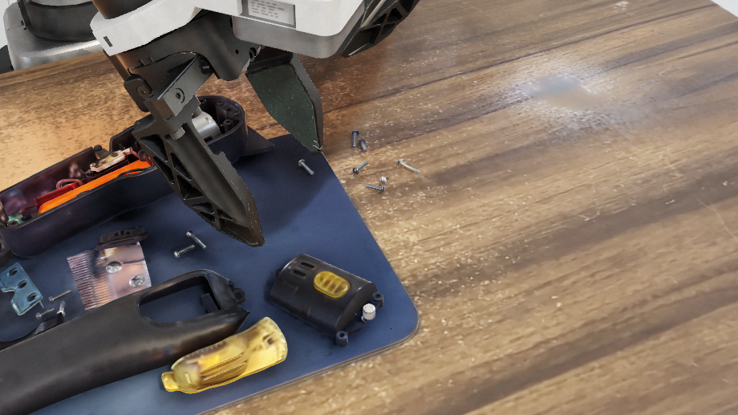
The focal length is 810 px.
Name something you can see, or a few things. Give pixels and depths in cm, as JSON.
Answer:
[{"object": "black motor cover", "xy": [348, 301], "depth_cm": 39.1}, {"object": "black ridged block", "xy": [135, 234], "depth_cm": 44.3}, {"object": "blue bracket plate", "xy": [4, 278], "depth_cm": 42.8}]

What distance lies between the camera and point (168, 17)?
12.01 inches

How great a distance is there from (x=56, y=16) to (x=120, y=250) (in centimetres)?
29.0

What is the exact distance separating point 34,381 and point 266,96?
0.558ft

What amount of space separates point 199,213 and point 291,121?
0.08m

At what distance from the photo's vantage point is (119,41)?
314 mm

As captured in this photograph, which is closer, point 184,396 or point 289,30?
point 289,30

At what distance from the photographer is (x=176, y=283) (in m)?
0.42

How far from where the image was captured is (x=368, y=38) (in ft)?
1.51

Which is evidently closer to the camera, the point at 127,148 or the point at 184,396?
the point at 184,396

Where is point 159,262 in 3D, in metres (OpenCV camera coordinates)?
(-0.115, 0.030, 0.441)

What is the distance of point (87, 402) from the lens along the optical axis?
37.6 centimetres

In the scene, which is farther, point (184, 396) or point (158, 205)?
point (158, 205)

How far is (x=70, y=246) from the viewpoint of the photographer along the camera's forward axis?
45.2 centimetres

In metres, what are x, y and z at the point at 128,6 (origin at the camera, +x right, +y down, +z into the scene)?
(-0.093, -0.078, 0.312)

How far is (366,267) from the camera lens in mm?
435

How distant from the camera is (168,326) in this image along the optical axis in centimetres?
38.6

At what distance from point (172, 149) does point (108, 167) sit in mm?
177
